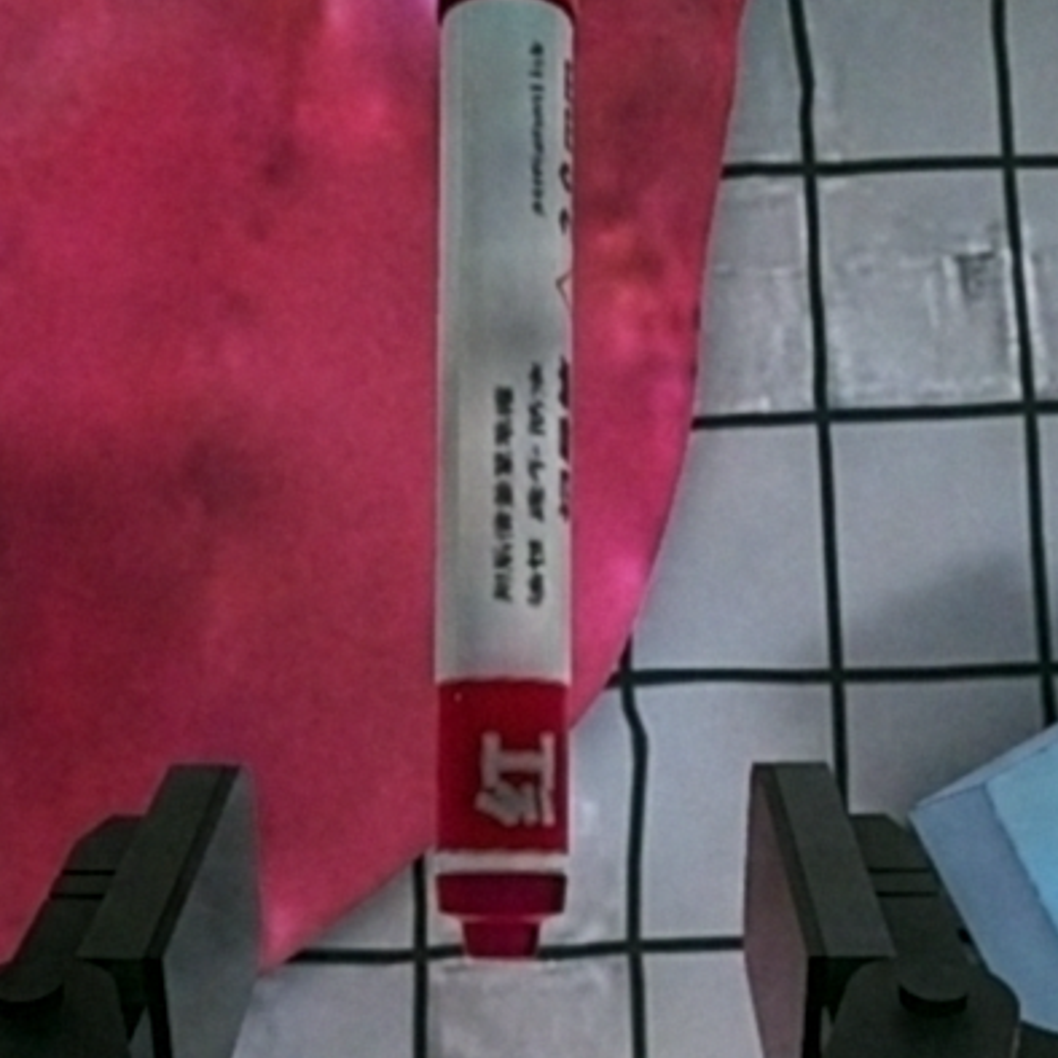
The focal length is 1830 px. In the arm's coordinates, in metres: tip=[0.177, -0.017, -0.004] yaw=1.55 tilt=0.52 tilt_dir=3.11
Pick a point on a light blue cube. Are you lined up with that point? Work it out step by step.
Light blue cube: pixel (1037, 847)
Spot straight below the gripper: (505, 878)
Offset right in the picture ≈ 0.080 m
Offset up in the picture ≈ 0.006 m
Picture right, in the arm's axes = (cos(yaw), sin(yaw)) = (cos(1.55), sin(1.55)) = (0.021, 1.000)
Picture up, in the arm's axes = (-sin(yaw), cos(yaw)) = (-1.000, 0.021)
Move = offset right × picture right + offset up × picture up = 0.080 × (0.021, 1.000) + 0.006 × (-1.000, 0.021) = (-0.004, 0.080) m
Goal = tip + move = (0.177, -0.017) + (-0.004, 0.080) = (0.173, 0.063) m
Distance to move = √((-0.004)² + 0.080²) = 0.080 m
Lined up (within 0.02 m)? 0.080 ≥ 0.02, so no
